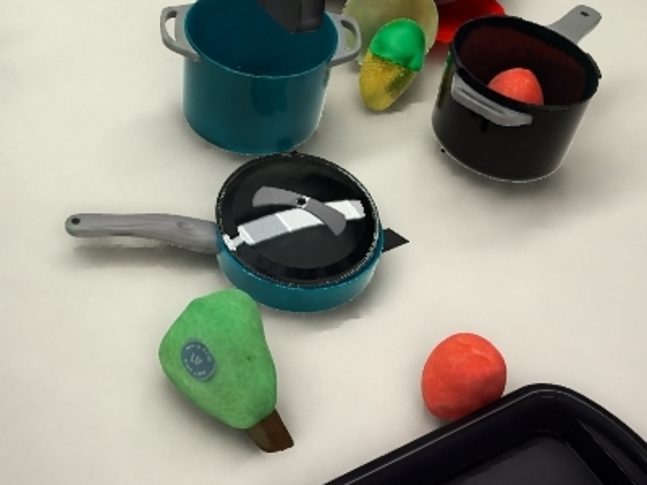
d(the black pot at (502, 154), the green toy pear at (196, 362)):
11.8 inches
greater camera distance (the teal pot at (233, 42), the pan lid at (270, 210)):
The teal pot
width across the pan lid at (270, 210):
4.4 inches
